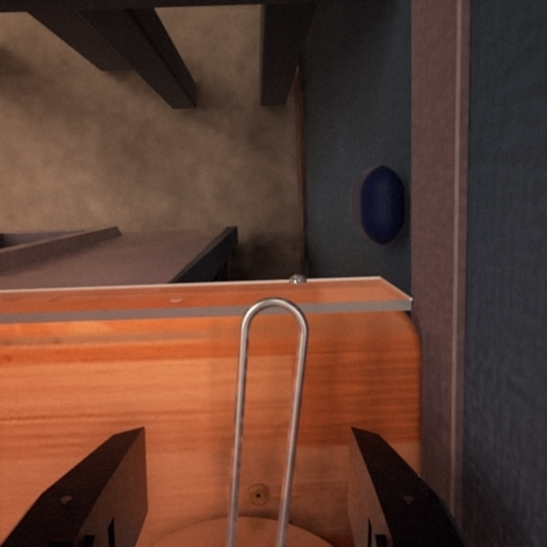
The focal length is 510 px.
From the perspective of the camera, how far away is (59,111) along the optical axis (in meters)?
0.59

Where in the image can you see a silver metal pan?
(260, 531)

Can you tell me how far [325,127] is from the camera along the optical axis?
1.261 feet

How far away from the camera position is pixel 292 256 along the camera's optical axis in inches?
24.63

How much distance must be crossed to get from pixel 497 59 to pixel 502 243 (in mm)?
40

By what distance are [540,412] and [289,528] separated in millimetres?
94

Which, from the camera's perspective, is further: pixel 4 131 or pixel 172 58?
pixel 4 131

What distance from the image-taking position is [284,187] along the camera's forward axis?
613mm

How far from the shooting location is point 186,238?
0.44 meters

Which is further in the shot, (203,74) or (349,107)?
(203,74)

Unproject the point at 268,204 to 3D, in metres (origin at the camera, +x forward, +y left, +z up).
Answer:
(0.615, 0.006, 0.082)

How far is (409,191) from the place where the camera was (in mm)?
181

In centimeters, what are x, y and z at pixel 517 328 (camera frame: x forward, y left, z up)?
(10.9, -5.2, -1.2)

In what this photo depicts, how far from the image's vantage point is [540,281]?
0.10m

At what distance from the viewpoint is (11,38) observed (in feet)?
1.90

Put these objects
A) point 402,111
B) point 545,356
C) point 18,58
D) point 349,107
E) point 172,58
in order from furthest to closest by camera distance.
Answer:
point 18,58, point 172,58, point 349,107, point 402,111, point 545,356

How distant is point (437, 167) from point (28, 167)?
0.57 m

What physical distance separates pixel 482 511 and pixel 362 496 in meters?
0.04
